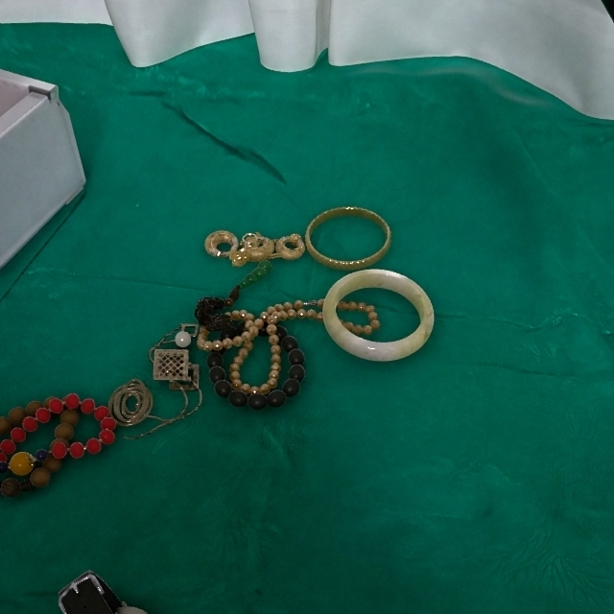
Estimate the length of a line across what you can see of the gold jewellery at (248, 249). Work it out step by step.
True size ≈ 7.8 cm
Edges: (205, 247), (303, 252)
Size in pixels = √((303 - 205)² + (252 - 247)²) = 98 px
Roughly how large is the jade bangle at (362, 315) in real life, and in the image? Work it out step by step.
True size ≈ 7.8 cm
Edges: (323, 315), (433, 315)
Size in pixels = 433 - 323 = 110 px
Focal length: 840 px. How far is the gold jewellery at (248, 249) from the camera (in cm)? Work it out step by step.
Depth = focal length × true size / size in pixels = 840 × 7.8 / 98 = 66.9 cm
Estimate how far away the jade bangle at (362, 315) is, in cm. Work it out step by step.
Depth = focal length × true size / size in pixels = 840 × 7.8 / 110 = 59.6 cm
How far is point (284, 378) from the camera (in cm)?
58.8
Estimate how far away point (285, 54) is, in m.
0.828
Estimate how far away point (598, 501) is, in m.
0.507
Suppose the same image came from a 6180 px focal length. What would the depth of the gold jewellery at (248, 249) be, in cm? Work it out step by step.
Depth = focal length × true size / size in pixels = 6180 × 7.8 / 98 = 491.9 cm
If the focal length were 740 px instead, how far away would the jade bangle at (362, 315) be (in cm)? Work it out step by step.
Depth = focal length × true size / size in pixels = 740 × 7.8 / 110 = 52.5 cm
